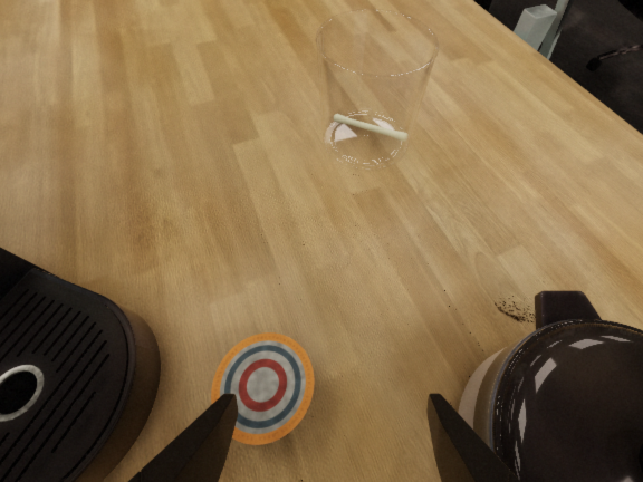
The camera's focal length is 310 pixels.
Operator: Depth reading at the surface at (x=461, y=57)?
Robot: 36.8 cm
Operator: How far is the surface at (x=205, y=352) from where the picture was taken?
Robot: 21.1 cm
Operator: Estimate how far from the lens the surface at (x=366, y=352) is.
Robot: 20.4 cm
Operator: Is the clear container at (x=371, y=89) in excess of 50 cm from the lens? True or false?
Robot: false
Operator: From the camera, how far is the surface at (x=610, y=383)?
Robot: 12.1 cm
